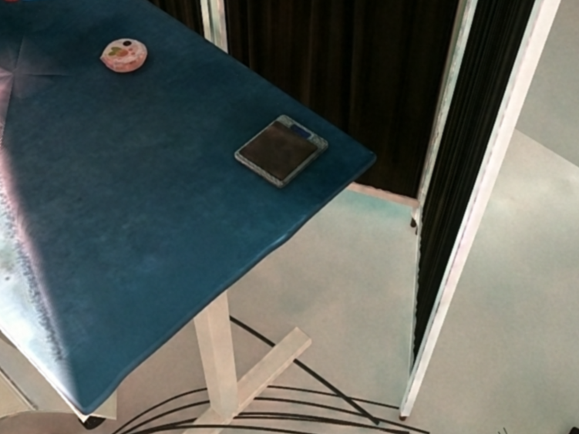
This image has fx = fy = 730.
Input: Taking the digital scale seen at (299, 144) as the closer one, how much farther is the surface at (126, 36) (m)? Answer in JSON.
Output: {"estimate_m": 0.2}
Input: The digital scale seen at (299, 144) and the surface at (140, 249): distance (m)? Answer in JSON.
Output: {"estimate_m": 0.3}
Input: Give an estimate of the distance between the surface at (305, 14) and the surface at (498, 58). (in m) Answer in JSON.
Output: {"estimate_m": 0.7}
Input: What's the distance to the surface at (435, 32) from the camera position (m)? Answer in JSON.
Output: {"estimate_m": 1.5}
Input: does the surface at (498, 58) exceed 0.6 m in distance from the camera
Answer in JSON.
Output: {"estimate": true}
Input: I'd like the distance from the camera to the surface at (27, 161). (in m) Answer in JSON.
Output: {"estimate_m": 1.2}
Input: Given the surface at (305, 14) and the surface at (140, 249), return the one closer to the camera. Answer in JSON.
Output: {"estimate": "surface at (140, 249)"}
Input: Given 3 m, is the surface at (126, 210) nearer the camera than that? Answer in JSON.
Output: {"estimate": true}
